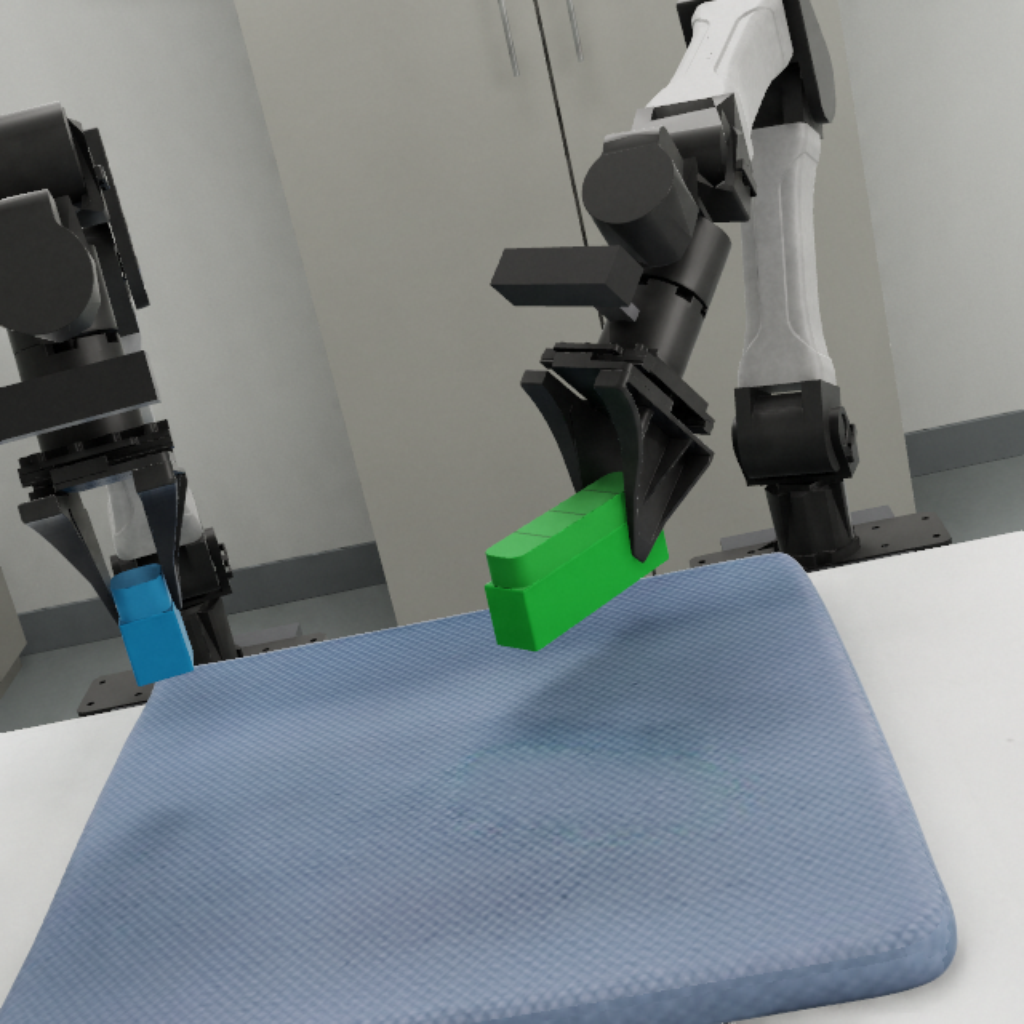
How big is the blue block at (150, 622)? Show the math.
Real span ≈ 6.5 cm
Endpoints: (133, 568), (168, 678)
Apparent span = √((168 − 133)² + (678 − 568)²) = 115 px
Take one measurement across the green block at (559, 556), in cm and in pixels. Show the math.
Real span ≈ 6.6 cm
Endpoints: (534, 518), (596, 610)
Apparent span = √((596 − 534)² + (610 − 518)²) = 111 px
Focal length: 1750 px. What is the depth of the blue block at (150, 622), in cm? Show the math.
Depth = focal length × real span ÷ apparent span = 1750 × 6.5 ÷ 115 = 98.9 cm
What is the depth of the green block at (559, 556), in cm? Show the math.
Depth = focal length × real span ÷ apparent span = 1750 × 6.6 ÷ 111 = 104.1 cm
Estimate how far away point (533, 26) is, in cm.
266.4
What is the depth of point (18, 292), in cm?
85.5
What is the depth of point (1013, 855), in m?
0.812
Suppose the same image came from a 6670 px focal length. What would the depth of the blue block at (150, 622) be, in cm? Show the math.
Depth = focal length × real span ÷ apparent span = 6670 × 6.5 ÷ 115 = 377.0 cm
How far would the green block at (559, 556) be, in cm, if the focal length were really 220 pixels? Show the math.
Depth = focal length × real span ÷ apparent span = 220 × 6.6 ÷ 111 = 13.1 cm
